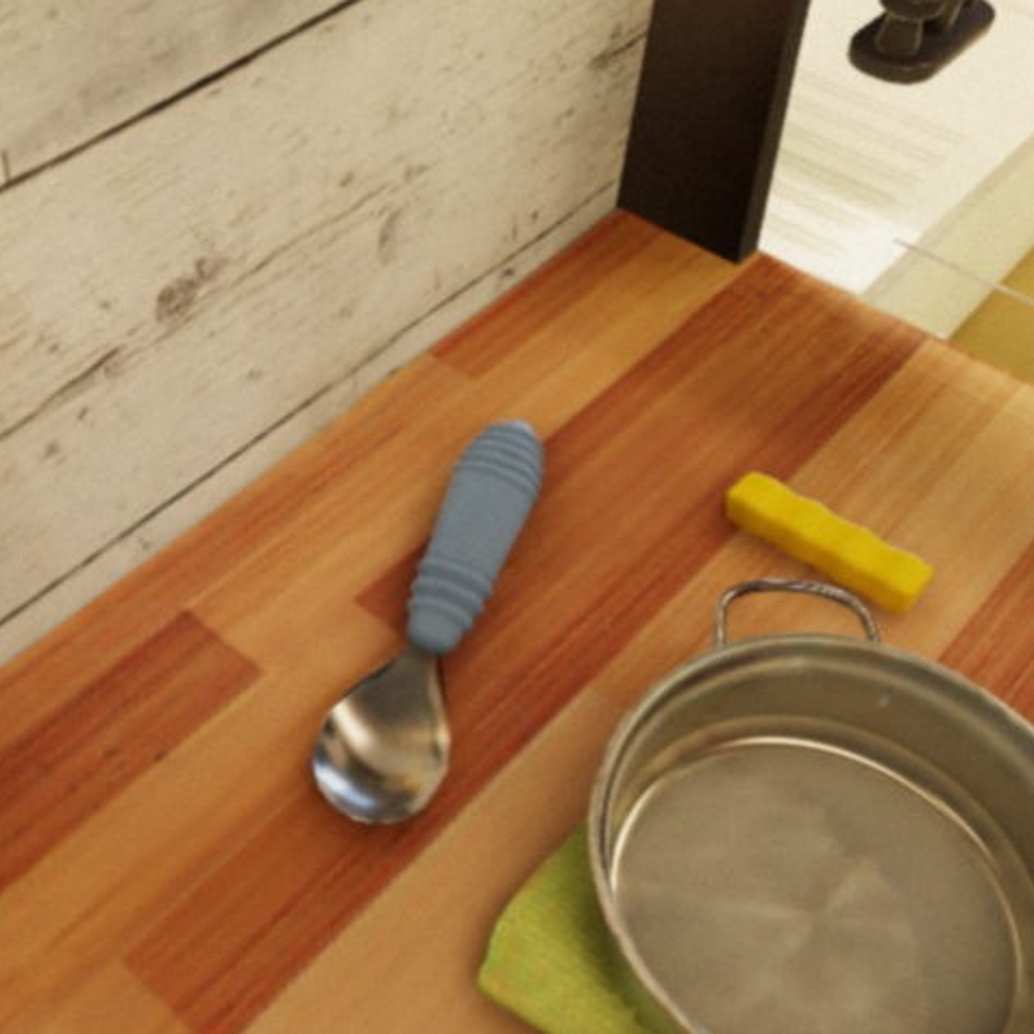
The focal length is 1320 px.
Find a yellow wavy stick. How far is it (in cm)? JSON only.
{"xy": [828, 549], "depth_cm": 33.3}
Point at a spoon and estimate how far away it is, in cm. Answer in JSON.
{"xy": [382, 778], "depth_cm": 29.7}
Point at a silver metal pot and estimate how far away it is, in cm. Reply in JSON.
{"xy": [845, 806], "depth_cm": 28.3}
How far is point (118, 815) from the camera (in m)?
0.29
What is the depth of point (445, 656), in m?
0.32
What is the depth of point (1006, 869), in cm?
27.1
